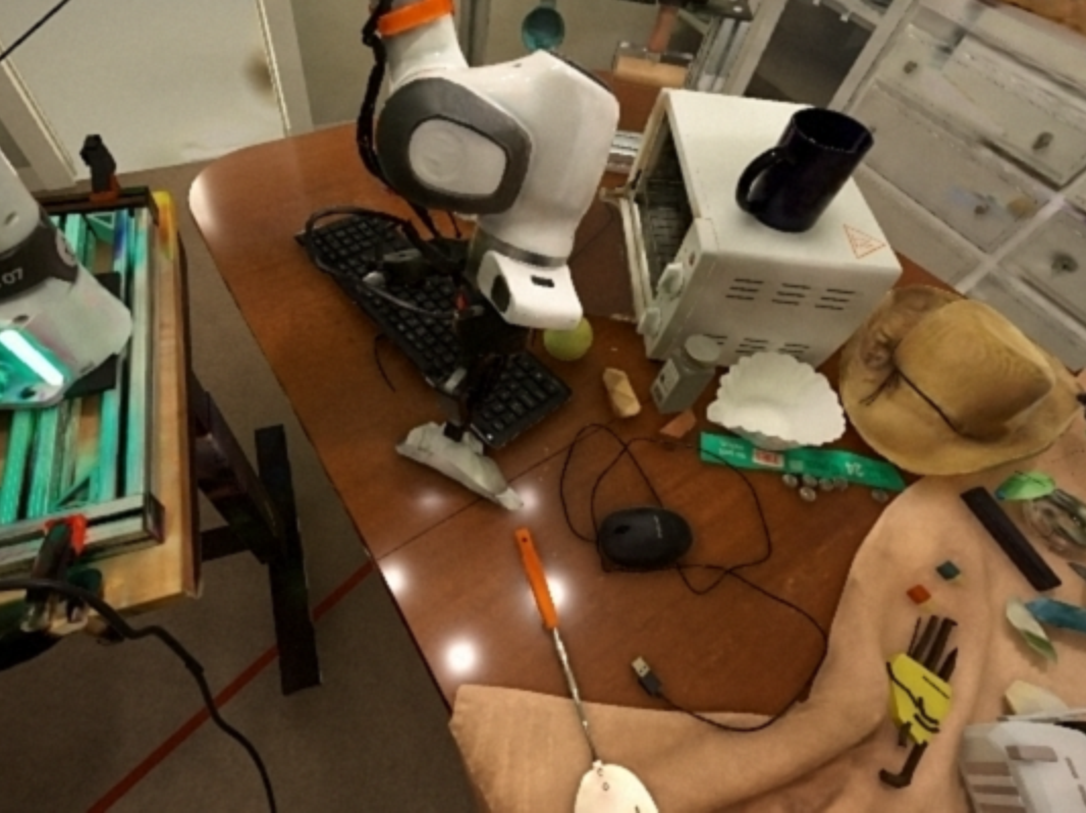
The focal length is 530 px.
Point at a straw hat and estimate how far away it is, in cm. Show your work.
Pixel: (911, 357)
Endpoints: (891, 462), (1010, 322)
Size in pixels = √((1010 - 891)² + (462 - 322)²) = 184 px
True size ≈ 23.6 cm
Depth = focal length × true size / size in pixels = 530 × 23.6 / 184 = 68.0 cm
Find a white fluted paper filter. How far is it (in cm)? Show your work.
Pixel: (811, 412)
Endpoints: (760, 448), (803, 362)
Size in pixels = √((803 - 760)² + (448 - 362)²) = 96 px
True size ≈ 12.6 cm
Depth = focal length × true size / size in pixels = 530 × 12.6 / 96 = 69.6 cm
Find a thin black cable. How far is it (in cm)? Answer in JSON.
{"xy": [653, 685], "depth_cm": 50.0}
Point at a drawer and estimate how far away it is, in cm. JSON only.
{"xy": [1066, 276], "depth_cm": 146.0}
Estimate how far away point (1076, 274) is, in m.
1.441
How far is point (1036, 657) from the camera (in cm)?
55.2
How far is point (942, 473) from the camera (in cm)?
61.0
